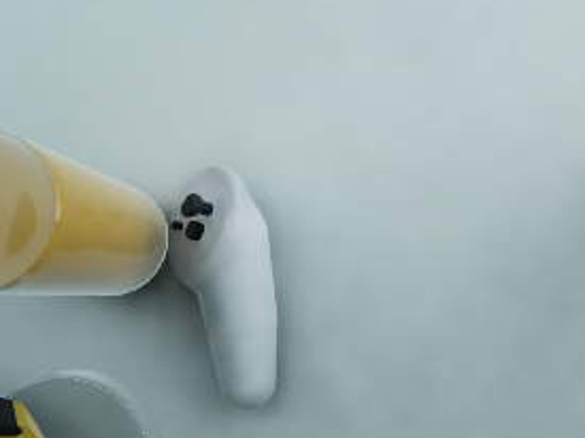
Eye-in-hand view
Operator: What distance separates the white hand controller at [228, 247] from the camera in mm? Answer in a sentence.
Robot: I'd say 305mm.
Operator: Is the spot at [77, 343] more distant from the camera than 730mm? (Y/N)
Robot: N
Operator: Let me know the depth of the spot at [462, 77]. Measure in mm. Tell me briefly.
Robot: 349mm or so.
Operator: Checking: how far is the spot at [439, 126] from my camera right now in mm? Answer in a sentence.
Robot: The camera is 347mm from the spot at [439, 126].
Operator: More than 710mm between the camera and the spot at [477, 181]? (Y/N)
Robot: N
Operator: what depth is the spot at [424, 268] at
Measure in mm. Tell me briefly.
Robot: Somewhere near 337mm.
